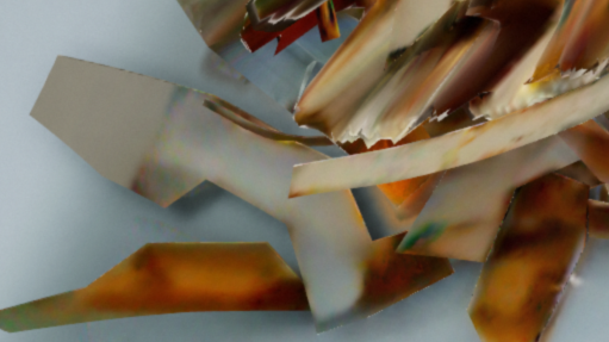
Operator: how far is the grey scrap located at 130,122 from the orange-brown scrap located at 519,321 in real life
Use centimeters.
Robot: 15.8 cm
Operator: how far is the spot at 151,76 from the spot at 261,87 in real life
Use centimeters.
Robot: 5.2 cm
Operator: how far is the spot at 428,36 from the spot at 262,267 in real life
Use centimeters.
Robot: 7.8 cm
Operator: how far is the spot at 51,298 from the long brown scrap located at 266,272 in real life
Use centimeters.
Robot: 5.9 cm
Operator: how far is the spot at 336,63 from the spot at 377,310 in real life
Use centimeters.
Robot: 6.6 cm
